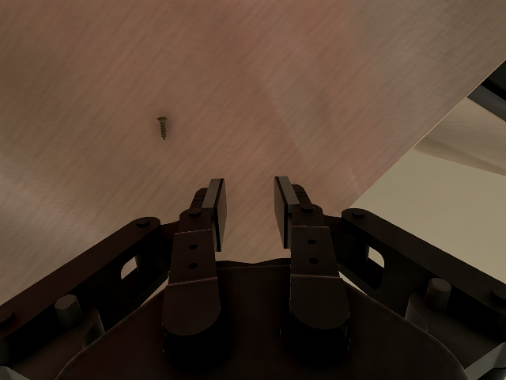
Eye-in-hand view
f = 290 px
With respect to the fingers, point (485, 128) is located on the right.
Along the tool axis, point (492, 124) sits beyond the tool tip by two hundred three millimetres.
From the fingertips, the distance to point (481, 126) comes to three hundred seventy-three millimetres.
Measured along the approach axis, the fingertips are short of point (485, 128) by two hundred twenty-seven millimetres.
